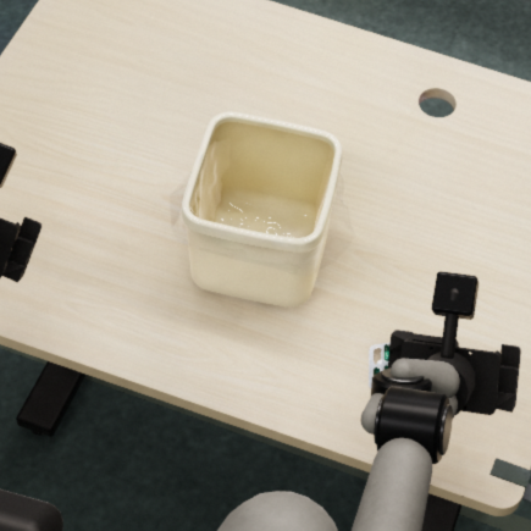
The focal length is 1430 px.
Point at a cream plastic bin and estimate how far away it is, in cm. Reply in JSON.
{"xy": [233, 280], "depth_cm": 163.5}
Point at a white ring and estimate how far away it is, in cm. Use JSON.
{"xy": [187, 200], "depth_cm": 156.2}
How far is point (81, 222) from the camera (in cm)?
170.6
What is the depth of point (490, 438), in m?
1.591
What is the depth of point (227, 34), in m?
1.914
